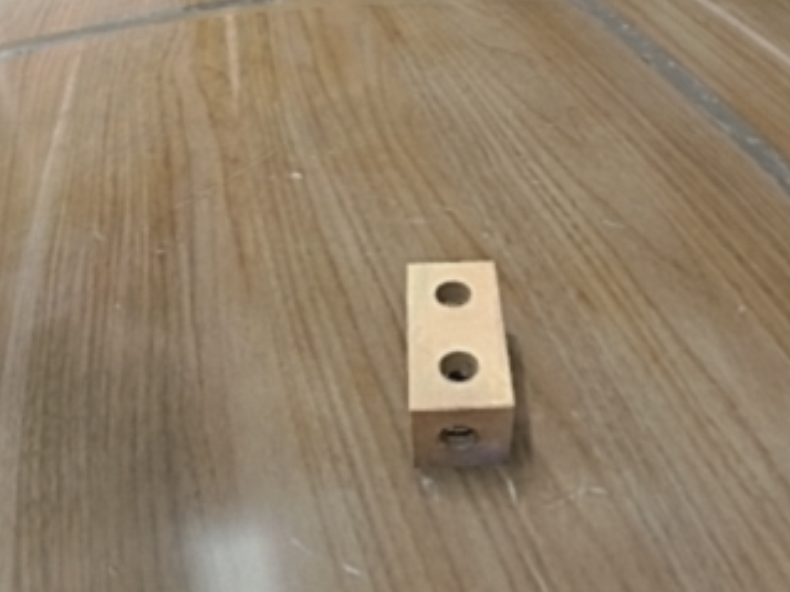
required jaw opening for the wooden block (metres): 0.029
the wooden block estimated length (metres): 0.066
